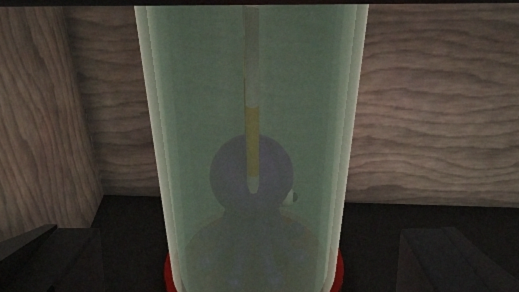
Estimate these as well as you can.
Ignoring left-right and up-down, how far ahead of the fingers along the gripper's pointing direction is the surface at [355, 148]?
roughly 6.7cm
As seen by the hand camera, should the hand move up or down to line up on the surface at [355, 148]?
up
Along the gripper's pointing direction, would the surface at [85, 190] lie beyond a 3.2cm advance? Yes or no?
yes
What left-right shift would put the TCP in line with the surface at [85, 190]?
left 6.0cm
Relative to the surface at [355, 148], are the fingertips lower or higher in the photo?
lower
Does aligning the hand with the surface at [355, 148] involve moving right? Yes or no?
yes
